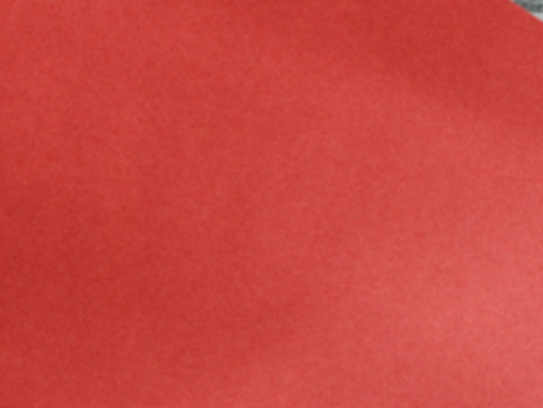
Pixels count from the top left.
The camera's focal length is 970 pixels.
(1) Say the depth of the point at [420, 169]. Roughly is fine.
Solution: 20cm
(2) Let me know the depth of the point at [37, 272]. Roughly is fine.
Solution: 20cm
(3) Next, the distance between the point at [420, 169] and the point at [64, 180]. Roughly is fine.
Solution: 7cm
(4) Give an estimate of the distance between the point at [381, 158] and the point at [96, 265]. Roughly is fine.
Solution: 6cm
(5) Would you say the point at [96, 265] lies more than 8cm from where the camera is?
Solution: yes
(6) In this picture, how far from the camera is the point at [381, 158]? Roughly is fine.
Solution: 20cm
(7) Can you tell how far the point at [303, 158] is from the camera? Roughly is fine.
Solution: 20cm
